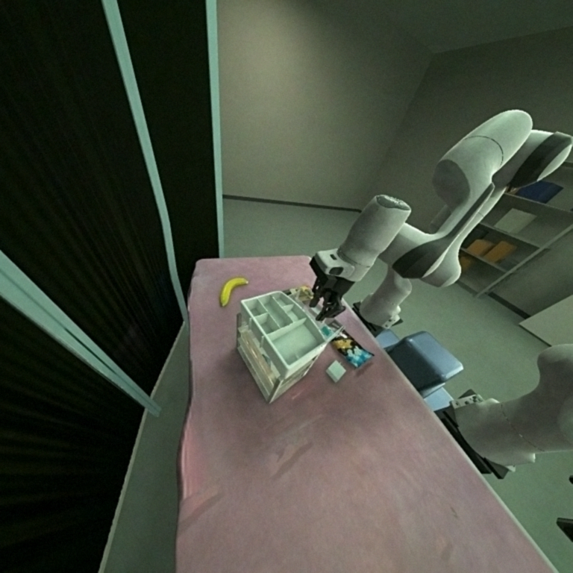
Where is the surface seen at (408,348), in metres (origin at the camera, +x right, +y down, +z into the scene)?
(0.560, 0.283, 0.787)

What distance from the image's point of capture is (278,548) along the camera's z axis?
33.4 cm

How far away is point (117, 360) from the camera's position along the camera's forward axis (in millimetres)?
624

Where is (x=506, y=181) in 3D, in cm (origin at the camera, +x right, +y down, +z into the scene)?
(57.7, -27.5, 45.0)

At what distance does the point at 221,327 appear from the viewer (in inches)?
25.56

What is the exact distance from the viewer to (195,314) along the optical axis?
666 millimetres

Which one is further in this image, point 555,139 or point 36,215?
point 555,139

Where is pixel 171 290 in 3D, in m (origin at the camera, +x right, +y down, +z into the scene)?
(-0.656, 0.023, 0.974)

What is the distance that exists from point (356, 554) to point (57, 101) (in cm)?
111.8

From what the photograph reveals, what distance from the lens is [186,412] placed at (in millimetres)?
451

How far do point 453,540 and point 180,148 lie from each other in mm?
1481

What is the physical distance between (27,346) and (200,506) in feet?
1.594

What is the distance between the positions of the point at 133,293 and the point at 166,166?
536 mm

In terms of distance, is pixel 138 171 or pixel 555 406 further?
pixel 138 171

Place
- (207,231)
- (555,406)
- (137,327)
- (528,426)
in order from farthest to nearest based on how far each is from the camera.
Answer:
(207,231)
(137,327)
(528,426)
(555,406)

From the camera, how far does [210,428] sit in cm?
43.7

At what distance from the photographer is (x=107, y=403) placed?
58.3 centimetres

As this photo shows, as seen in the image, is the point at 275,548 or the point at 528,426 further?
the point at 528,426

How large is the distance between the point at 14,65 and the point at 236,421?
2.731ft

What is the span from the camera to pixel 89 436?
0.512 meters

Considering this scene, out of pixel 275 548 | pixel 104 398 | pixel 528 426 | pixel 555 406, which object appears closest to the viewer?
pixel 275 548

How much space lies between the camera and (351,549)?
13.78 inches

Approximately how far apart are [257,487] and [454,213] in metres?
0.738
